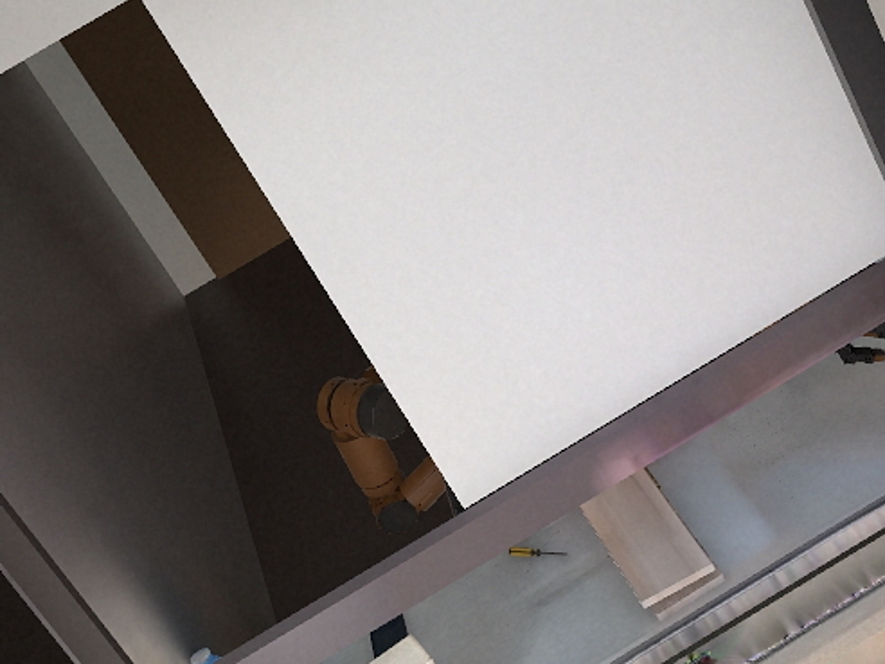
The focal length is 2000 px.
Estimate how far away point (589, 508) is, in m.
4.447
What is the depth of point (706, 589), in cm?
411.3
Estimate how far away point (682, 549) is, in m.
4.180
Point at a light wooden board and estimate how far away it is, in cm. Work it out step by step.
Location: (634, 540)
Edge pixels: (617, 565), (685, 522)
Size in the image = √((685 - 617)² + (565 - 522)²) = 80 px
Physical size ≈ 17.3 cm
Distance = focal length × physical size / size in the image = 2000 × 17.3 / 80 = 432.5 cm
